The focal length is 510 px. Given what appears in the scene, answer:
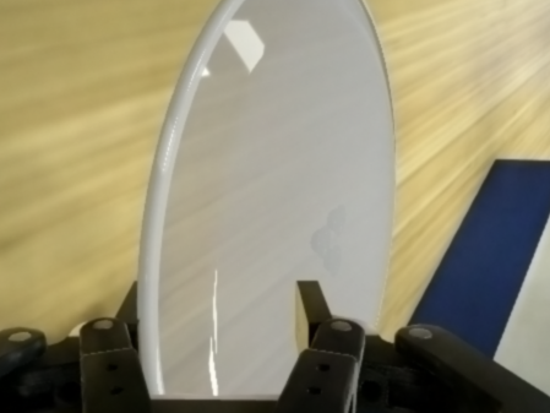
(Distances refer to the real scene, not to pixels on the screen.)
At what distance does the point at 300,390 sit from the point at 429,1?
0.346 meters

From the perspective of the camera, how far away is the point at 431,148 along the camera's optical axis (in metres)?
0.407

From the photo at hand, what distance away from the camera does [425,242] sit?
0.420m

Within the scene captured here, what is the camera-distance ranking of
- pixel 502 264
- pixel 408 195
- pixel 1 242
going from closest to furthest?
pixel 1 242, pixel 408 195, pixel 502 264

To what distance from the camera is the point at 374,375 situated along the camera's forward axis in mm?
126

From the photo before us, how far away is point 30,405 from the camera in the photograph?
120 millimetres

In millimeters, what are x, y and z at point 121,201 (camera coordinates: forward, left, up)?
(181, 55, 2)

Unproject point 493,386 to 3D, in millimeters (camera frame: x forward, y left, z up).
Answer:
(104, -43, -36)

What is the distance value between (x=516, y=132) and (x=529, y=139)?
0.068 metres

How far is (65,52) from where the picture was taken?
0.158m

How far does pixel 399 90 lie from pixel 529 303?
185mm

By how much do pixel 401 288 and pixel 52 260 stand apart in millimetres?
288

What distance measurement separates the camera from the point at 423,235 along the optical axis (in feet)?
1.358

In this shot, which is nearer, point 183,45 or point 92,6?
point 92,6

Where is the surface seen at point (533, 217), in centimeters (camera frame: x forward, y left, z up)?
(45.8, -22.3, -1.0)

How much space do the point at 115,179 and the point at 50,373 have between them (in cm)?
7.7

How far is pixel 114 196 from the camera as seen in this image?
0.178 metres

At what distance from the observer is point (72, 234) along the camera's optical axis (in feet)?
0.546

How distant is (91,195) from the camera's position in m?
0.170

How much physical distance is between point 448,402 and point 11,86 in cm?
14.5

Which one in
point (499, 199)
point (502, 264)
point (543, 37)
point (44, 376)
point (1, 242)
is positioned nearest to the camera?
point (44, 376)

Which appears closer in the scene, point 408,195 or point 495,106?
point 408,195
